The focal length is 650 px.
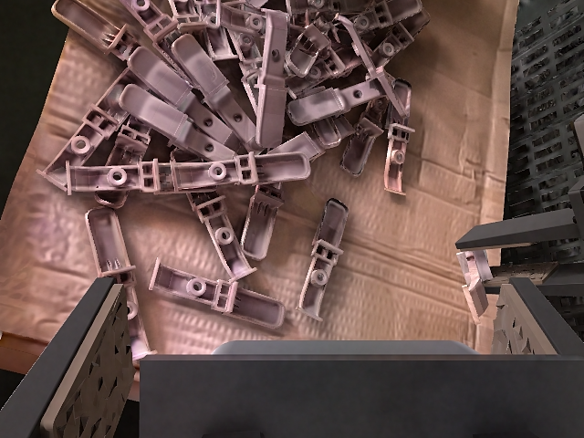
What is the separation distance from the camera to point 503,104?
0.64 m

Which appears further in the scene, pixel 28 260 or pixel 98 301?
pixel 28 260

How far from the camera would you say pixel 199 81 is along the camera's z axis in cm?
45.7

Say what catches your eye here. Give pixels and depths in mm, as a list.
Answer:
- mauve clip (473,266): 363 mm
- loose clip (243,304): 451 mm

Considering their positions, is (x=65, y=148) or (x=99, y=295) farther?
(x=65, y=148)

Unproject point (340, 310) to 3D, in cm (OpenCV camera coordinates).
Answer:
(3.7, 6.9, 49.0)

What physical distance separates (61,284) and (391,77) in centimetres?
32.1

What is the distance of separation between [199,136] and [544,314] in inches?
14.04

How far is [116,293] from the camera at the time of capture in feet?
0.44

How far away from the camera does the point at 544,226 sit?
13.54 inches

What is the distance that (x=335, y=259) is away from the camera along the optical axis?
490 millimetres

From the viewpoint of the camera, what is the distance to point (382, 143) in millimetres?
556

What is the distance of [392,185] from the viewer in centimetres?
54.5

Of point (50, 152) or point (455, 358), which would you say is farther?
point (50, 152)

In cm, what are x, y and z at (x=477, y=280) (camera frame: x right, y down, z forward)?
(9.7, 3.2, 34.2)

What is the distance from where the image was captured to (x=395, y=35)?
57.0 cm

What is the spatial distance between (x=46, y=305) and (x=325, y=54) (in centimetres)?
28.0

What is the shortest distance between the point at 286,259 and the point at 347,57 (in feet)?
0.58
